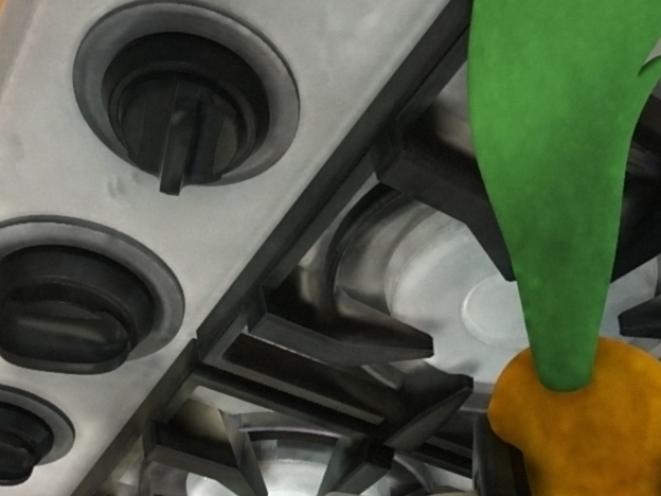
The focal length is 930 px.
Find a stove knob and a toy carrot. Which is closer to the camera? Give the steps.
Stove knob: pixel (68, 287), depth ≈ 24.4 cm
Toy carrot: pixel (608, 477), depth ≈ 14.6 cm
Comparison: 14.6 < 24.4
Answer: toy carrot
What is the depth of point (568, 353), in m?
0.146
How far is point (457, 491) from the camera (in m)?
0.354
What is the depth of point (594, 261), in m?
0.143
